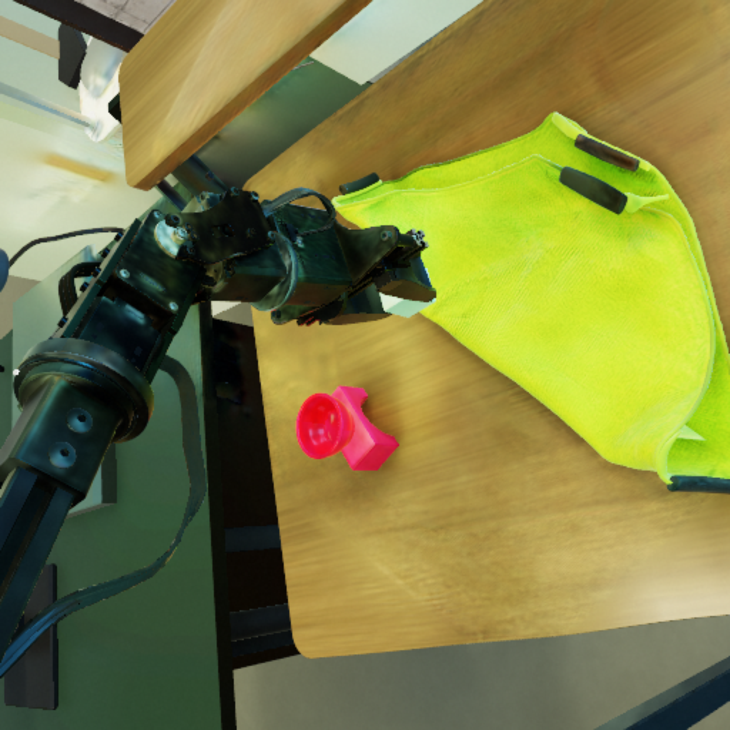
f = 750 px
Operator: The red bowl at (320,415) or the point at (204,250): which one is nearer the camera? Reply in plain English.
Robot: Depth-wise, of the red bowl at (320,415) and the point at (204,250), the nearer is the point at (204,250).
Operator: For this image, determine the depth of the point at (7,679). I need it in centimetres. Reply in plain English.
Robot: Relative to the camera, the point at (7,679) sits at a depth of 111.4 cm.
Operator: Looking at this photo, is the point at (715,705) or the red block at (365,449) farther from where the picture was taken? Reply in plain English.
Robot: As for the point at (715,705) and the red block at (365,449), the farther away is the point at (715,705).
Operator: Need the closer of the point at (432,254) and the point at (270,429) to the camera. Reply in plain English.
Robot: In the depth comparison of the point at (432,254) and the point at (270,429), the closer one is the point at (432,254).
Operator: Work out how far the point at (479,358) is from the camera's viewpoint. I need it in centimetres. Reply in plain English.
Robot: From the lens, the point at (479,358) is about 51.1 cm away.
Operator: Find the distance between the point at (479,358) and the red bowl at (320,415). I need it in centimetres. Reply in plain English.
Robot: A straight line from the point at (479,358) to the red bowl at (320,415) would be 12.8 cm long.
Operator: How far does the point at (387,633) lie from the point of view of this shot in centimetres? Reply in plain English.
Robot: In camera coordinates, the point at (387,633) has a depth of 54.0 cm.
